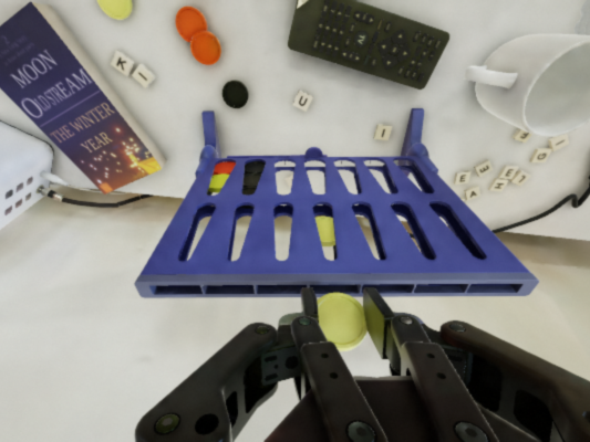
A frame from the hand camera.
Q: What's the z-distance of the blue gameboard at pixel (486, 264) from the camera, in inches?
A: ~7.5 in
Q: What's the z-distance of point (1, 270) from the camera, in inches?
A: ~12.8 in
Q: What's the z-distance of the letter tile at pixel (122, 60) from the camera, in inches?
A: ~12.2 in
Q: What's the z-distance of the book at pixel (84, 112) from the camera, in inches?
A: ~12.6 in
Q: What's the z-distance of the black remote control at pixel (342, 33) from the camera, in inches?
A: ~11.1 in
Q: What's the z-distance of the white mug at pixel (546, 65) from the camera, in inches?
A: ~9.4 in
